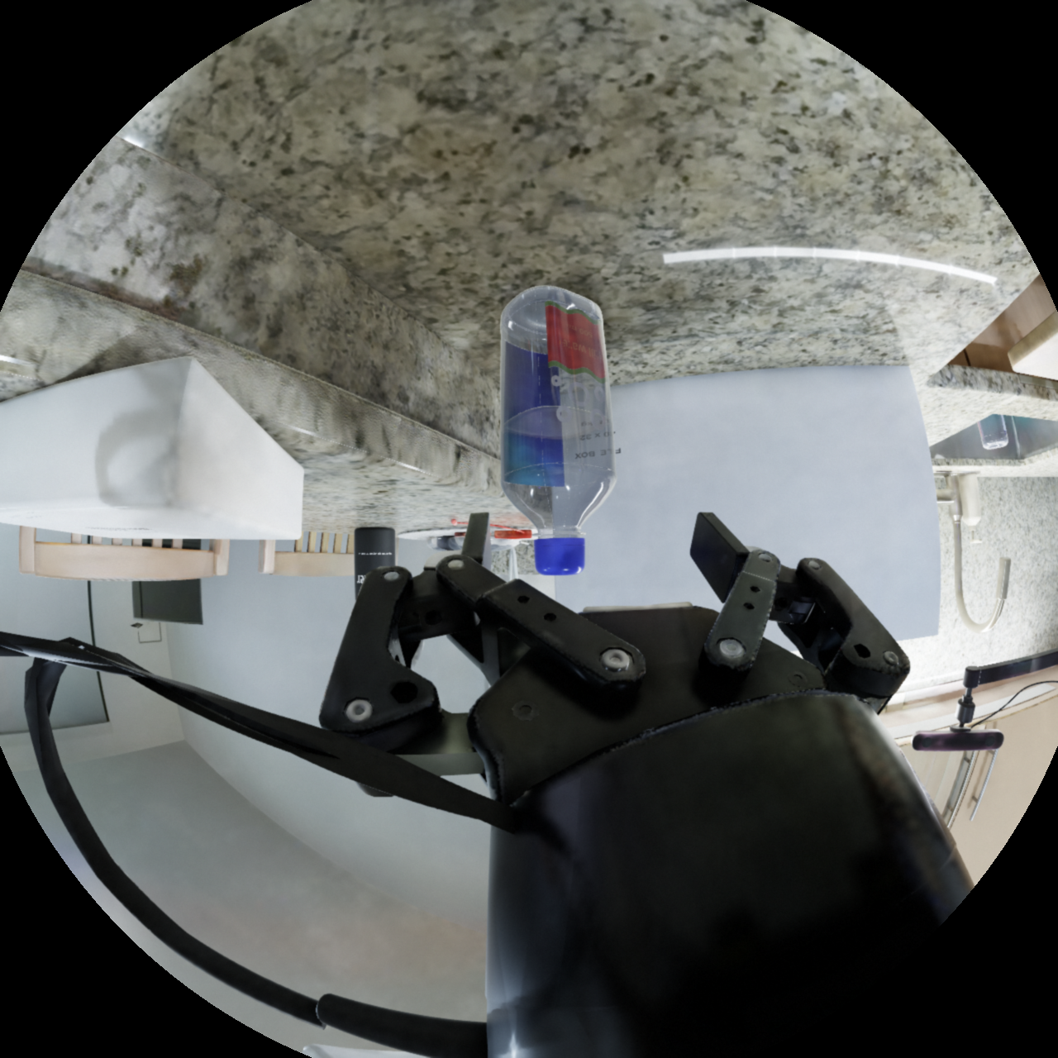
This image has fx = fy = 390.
Measure the width of the bottle seen at (546, 334) from the image.
Roughly 68 mm.
How far off is the bottle seen at (546, 334) from whoever took this picture?
209 mm from the camera.
